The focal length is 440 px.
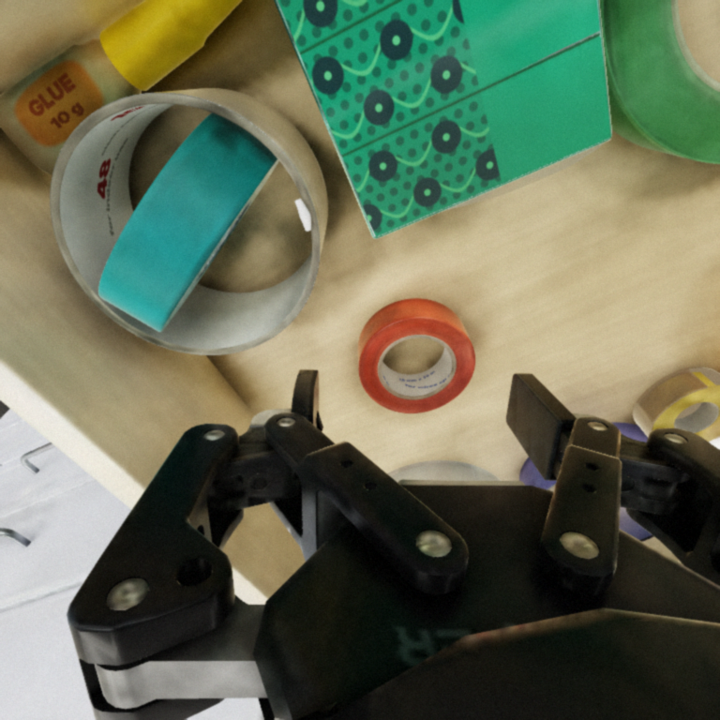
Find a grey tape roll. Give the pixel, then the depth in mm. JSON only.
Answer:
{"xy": [89, 197], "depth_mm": 144}

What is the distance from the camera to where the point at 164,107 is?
0.15 m

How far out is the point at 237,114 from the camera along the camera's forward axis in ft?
0.38

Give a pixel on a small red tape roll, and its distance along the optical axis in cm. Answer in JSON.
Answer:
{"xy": [425, 313], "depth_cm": 18.7}

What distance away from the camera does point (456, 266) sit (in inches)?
7.61

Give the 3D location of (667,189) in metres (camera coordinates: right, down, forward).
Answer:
(0.124, -0.069, 0.177)

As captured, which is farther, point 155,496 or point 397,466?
point 397,466

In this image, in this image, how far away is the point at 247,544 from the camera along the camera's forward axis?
19.0 cm

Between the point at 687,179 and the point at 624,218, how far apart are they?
1.00 inches

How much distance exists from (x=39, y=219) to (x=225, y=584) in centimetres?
14.8

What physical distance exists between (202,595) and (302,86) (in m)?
0.16

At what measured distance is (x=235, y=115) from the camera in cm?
11.7

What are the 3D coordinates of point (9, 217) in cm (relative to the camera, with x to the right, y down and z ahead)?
(-11.3, -4.6, 14.1)

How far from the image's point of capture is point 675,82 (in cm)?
13.4

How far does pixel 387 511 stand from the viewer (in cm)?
8.1

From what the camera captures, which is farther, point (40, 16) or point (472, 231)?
point (472, 231)

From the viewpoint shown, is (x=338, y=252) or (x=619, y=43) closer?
(x=619, y=43)

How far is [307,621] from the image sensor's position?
0.222ft

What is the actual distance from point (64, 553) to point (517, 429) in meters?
0.46

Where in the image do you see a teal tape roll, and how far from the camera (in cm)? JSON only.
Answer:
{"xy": [157, 256], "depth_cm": 11.4}
